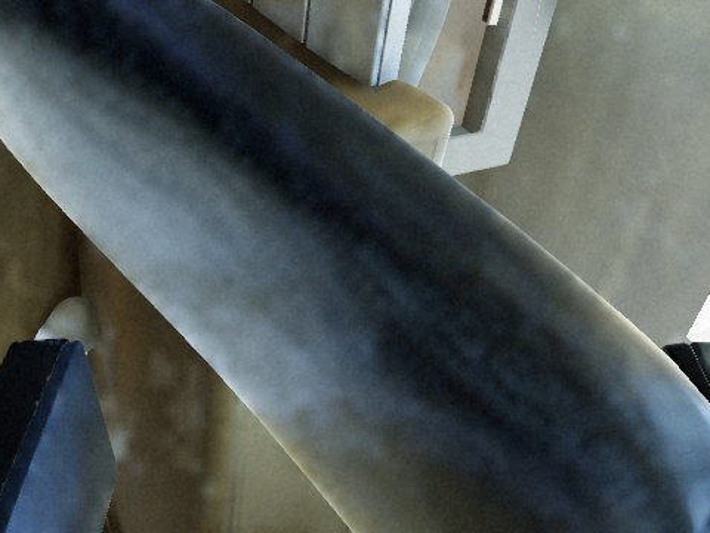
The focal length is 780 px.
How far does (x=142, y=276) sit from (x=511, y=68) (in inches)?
13.93

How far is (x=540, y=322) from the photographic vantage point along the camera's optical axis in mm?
63

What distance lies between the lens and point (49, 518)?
0.07 meters

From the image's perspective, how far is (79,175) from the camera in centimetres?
12.0

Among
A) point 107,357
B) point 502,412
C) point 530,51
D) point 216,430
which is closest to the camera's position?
point 502,412

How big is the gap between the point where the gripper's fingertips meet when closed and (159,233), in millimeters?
36

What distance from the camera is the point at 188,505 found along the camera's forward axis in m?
0.47

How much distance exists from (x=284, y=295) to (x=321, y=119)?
0.02 metres

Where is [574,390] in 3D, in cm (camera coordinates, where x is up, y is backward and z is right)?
(-0.9, -5.9, 1.7)

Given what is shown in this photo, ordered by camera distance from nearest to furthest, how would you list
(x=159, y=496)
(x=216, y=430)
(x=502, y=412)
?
(x=502, y=412) → (x=216, y=430) → (x=159, y=496)

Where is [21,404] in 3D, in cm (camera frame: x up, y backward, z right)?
(-1.3, -7.4, -3.2)

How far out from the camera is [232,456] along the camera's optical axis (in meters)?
0.42

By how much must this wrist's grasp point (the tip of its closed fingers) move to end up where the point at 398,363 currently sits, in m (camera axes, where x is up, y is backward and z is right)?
(0.004, 0.021, 0.003)

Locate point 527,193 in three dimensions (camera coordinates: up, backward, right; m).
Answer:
(0.050, -0.534, 0.118)

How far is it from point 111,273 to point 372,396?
48.2 centimetres

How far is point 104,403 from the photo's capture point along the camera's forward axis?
66.9 cm

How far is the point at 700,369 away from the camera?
7.8 cm

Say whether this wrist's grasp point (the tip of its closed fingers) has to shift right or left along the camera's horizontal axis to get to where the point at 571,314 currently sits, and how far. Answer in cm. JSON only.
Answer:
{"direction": "right", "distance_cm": 1.6}

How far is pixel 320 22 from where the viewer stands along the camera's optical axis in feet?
1.37

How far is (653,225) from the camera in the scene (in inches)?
17.70

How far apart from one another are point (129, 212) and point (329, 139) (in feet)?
0.14

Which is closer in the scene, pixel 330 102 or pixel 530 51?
pixel 330 102

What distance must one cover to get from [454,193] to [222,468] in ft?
1.23

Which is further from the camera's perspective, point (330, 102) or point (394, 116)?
point (394, 116)

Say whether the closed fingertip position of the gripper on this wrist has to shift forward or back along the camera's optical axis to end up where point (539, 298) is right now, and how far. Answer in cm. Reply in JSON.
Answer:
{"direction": "back", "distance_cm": 2.6}

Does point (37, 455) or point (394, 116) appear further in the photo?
point (394, 116)
